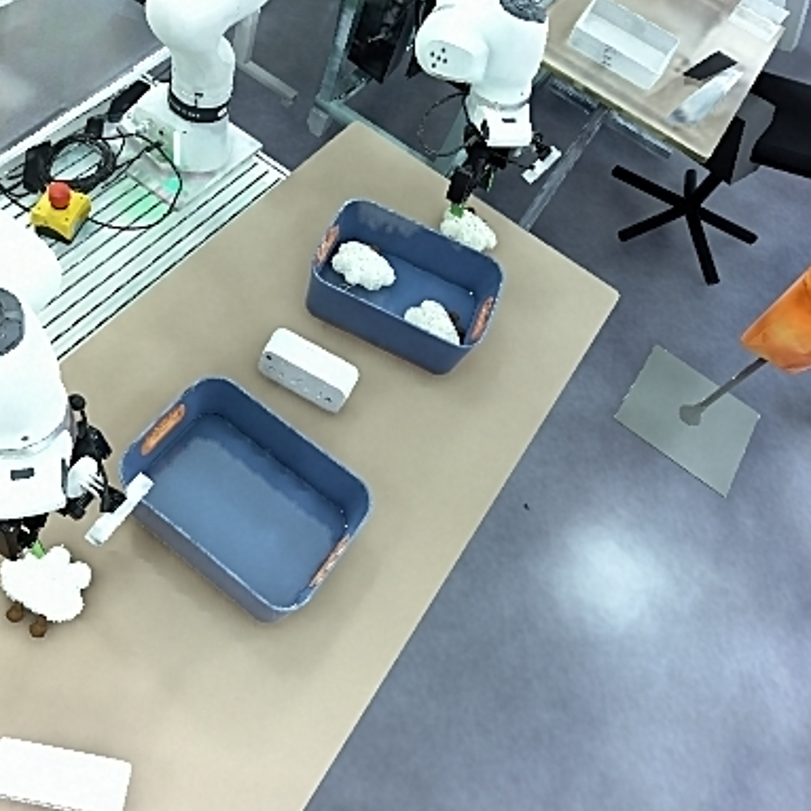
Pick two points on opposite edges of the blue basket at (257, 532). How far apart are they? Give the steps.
Physical size ~ 28.6 cm
Edges: (154, 421), (332, 568)
Size in the image = sqrt((332 - 154)**2 + (568 - 421)**2) = 231 px
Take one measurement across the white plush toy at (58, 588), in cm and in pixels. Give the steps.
Physical size ~ 8.4 cm
Edges: (13, 600), (88, 581)
Size in the image = sqrt((88 - 13)**2 + (600 - 581)**2) = 77 px
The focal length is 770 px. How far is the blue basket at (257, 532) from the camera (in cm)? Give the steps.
Depth = focal length * physical size / size in the image = 770 * 28.6 / 231 = 95.3 cm
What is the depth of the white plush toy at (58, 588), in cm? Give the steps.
Depth = focal length * physical size / size in the image = 770 * 8.4 / 77 = 84.0 cm
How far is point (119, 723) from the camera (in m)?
0.86
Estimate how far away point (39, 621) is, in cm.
88.0
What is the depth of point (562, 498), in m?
2.16
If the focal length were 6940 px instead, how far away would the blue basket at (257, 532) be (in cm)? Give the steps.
Depth = focal length * physical size / size in the image = 6940 * 28.6 / 231 = 859.2 cm
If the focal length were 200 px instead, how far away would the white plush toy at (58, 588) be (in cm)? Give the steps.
Depth = focal length * physical size / size in the image = 200 * 8.4 / 77 = 21.8 cm
